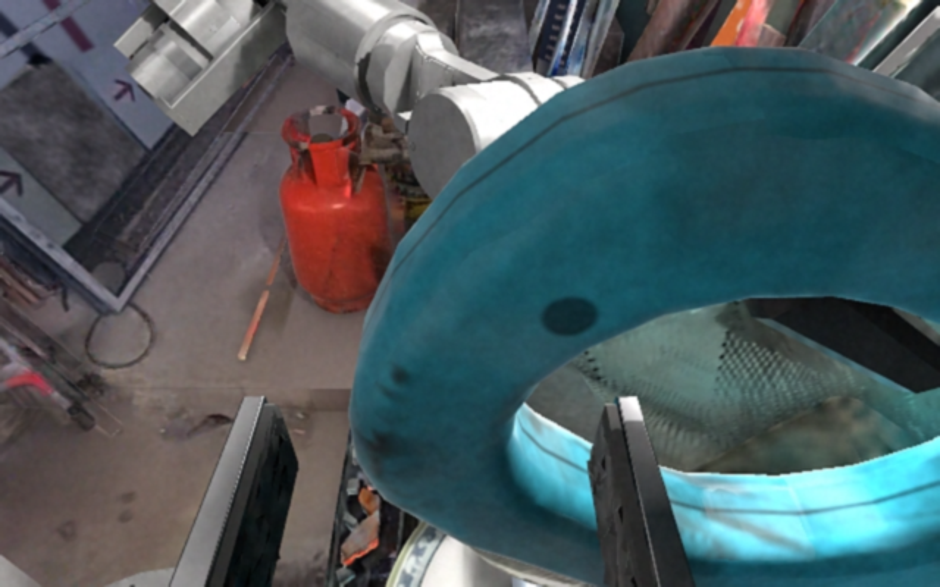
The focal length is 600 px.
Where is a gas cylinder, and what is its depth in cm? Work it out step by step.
Pixel: (353, 229)
Edge pixels: (314, 107), (356, 312)
Apparent size = sqrt((356 - 314)**2 + (312 - 107)**2) = 209 px
Actual size ~ 60.0 cm
Depth = focal length * actual size / apparent size = 600 * 60.0 / 209 = 172.2 cm
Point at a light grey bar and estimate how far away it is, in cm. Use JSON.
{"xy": [893, 66], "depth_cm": 54.4}
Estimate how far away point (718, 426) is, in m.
0.22
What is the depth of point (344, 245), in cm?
160.3
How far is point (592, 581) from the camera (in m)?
0.16
